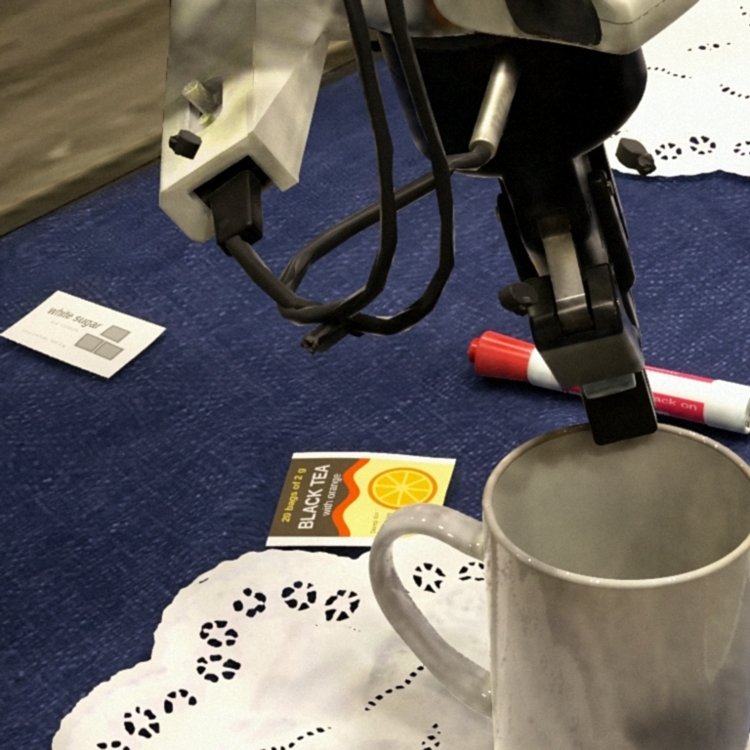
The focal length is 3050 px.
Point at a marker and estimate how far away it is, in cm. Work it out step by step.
Pixel: (682, 396)
Opposite edges: (694, 421), (704, 377)
Span in the image = √((704 − 694)² + (421 − 377)²) = 45 px
True span ≈ 1.7 cm
Distance = focal length × true span / span in the image = 3050 × 1.7 / 45 = 115.2 cm
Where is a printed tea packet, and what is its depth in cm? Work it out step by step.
Pixel: (364, 494)
Opposite edges: (279, 499), (444, 499)
Span in the image = 444 − 279 = 165 px
True span ≈ 6.4 cm
Distance = focal length × true span / span in the image = 3050 × 6.4 / 165 = 118.3 cm
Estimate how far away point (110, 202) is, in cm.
135.4
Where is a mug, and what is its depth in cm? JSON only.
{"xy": [660, 588], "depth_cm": 93.3}
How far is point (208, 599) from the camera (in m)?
1.10
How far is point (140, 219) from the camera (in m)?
1.34
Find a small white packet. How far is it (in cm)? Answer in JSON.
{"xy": [72, 324], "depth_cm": 127.2}
